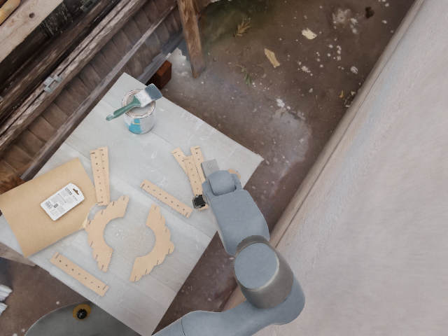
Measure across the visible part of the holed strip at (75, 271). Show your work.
Actual span ≈ 20.0 cm
Endpoints: (52, 256), (105, 291)
Span in pixels = √((105 - 52)² + (291 - 256)²) = 64 px
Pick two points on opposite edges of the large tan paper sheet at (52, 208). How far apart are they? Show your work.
Actual span ≈ 21.5 cm
Endpoints: (36, 177), (66, 235)
Span in pixels = √((66 - 36)² + (235 - 177)²) = 65 px
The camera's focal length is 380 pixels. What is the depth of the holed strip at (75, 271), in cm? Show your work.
Distance = focal length × actual span / span in pixels = 380 × 20.0 / 64 = 118.8 cm
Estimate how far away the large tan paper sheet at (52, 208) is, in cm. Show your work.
Distance = focal length × actual span / span in pixels = 380 × 21.5 / 65 = 125.7 cm
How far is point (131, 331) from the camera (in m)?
1.579
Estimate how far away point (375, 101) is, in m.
1.723
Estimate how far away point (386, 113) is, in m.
1.401
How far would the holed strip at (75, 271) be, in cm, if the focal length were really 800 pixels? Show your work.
Distance = focal length × actual span / span in pixels = 800 × 20.0 / 64 = 250.0 cm
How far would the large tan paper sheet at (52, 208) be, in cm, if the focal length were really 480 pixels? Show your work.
Distance = focal length × actual span / span in pixels = 480 × 21.5 / 65 = 158.8 cm
